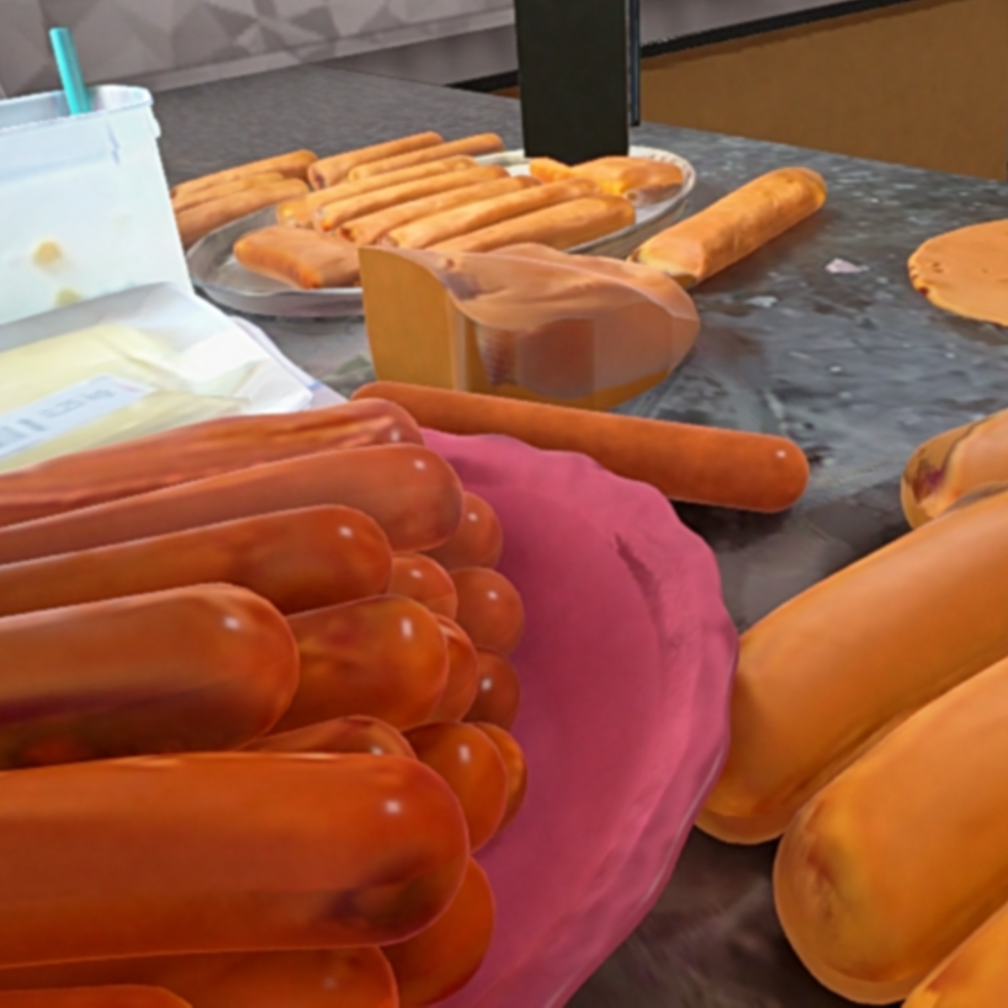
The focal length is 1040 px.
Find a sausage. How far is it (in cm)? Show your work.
Location: (159, 873)
Edge pixels: (189, 753), (202, 952)
Size in pixels = sqrt((202 - 189)^2 + (952 - 753)^2) = 199 px
Actual size ≈ 2.3 cm
Depth = focal length * actual size / size in pixels = 1040 * 2.3 / 199 = 12.0 cm
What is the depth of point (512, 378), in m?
0.347
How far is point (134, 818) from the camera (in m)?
0.122
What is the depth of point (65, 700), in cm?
13.9
